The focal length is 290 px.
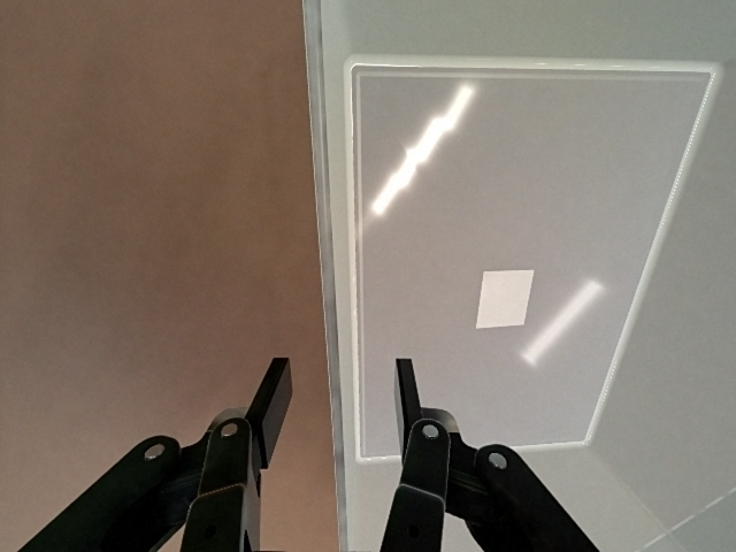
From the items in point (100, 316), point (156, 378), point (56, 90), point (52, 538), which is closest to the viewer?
point (52, 538)

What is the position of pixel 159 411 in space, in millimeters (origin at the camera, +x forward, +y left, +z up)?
(220, 159, -103)

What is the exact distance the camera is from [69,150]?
15.7 centimetres

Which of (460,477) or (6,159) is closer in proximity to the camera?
(460,477)

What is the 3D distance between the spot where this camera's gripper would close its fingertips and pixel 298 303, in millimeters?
78

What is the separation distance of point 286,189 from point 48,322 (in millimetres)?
180

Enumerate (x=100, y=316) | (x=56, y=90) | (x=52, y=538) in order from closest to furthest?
(x=52, y=538)
(x=56, y=90)
(x=100, y=316)

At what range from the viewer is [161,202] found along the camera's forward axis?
0.170 meters

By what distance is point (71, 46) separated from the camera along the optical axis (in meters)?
0.142

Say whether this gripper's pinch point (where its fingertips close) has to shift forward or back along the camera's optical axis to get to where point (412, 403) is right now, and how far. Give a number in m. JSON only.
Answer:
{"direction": "back", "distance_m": 0.032}

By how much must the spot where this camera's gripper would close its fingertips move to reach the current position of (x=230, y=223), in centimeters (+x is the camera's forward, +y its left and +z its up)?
(4.0, 7.3, 7.8)

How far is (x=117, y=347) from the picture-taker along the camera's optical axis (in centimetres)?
19.9

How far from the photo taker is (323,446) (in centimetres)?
24.9

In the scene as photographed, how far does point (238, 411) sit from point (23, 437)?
24.9 centimetres

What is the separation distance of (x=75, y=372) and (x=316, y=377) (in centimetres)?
16.7

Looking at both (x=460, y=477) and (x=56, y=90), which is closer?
(x=460, y=477)

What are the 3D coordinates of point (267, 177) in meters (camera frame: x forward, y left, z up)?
(0.171, 0.060, 0.058)

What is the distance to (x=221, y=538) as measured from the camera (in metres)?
0.060

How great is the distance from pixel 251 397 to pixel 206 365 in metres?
0.042

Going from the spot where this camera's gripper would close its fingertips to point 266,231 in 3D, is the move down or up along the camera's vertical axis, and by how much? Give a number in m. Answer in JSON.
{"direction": "up", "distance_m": 0.074}

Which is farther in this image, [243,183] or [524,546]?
[243,183]

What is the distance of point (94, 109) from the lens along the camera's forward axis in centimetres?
15.2

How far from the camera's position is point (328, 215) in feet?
0.270

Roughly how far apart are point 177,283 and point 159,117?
96 millimetres

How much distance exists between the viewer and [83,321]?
0.190 metres

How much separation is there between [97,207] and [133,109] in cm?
6.1

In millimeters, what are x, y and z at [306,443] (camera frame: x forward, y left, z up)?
(246, 52, -143)
